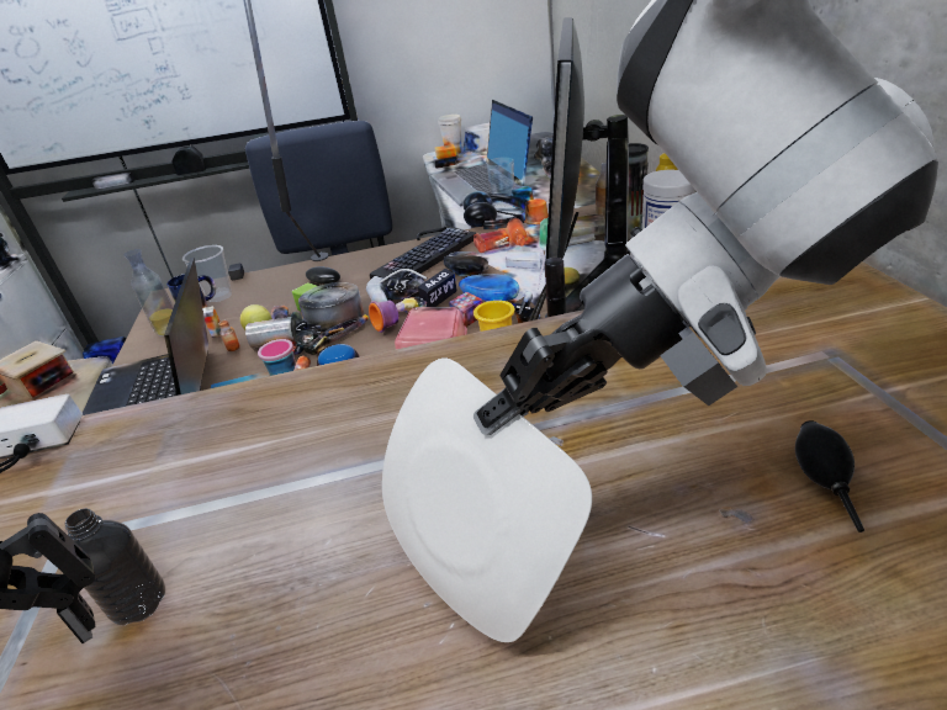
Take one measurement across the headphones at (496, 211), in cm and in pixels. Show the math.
Real span: about 18.3 cm
Edges: (463, 208), (525, 214)
Span in the image = sqrt((525 - 463)^2 + (214 - 208)^2) = 62 px
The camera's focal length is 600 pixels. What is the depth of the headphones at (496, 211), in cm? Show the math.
Distance = focal length * real span / span in the image = 600 * 18.3 / 62 = 177.1 cm
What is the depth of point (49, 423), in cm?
86.4
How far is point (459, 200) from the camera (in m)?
1.970
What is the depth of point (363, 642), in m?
0.576
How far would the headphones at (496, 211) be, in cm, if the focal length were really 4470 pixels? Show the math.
Distance = focal length * real span / span in the image = 4470 * 18.3 / 62 = 1319.4 cm
